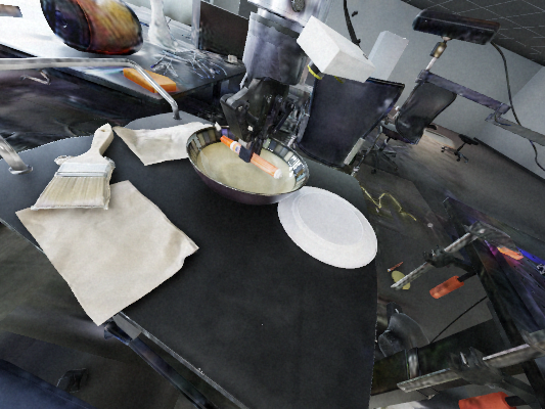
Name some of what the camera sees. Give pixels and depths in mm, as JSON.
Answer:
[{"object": "orange marker", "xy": [274, 173], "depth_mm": 314}, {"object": "beige paper", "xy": [166, 141], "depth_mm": 401}, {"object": "paint brush", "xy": [72, 188], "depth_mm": 254}, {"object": "white plate", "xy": [334, 244], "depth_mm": 313}, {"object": "chair", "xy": [335, 107], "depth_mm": 1175}]

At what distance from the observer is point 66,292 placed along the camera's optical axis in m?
0.789

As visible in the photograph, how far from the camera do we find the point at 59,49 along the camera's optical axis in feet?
3.116

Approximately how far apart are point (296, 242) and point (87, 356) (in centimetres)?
84.2

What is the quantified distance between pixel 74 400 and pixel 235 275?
331mm

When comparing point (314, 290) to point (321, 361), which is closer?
point (321, 361)

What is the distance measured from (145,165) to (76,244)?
6.25 inches

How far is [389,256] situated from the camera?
4.722 feet

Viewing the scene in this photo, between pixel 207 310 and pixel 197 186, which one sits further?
pixel 197 186

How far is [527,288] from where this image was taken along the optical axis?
305mm

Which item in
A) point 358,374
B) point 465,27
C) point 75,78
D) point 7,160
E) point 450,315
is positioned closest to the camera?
point 358,374

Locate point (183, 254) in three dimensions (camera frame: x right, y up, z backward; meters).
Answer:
(-0.097, -0.055, -0.233)

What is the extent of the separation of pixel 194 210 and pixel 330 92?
3.754 feet

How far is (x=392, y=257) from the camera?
144.1 centimetres

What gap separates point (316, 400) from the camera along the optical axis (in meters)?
0.180

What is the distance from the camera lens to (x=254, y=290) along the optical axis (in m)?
0.238

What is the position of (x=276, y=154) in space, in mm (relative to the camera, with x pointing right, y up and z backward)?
(11, 100, -416)

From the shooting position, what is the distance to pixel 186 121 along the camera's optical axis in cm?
49.5
